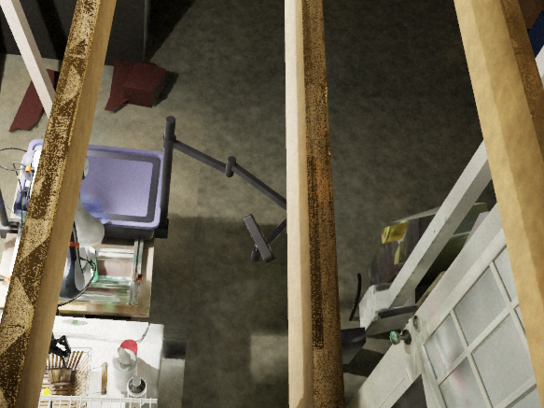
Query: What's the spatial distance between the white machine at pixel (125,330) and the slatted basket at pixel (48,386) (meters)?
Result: around 0.35 meters
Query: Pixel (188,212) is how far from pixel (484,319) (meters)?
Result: around 2.28 meters
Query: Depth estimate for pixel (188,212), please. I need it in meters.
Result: around 4.13 meters
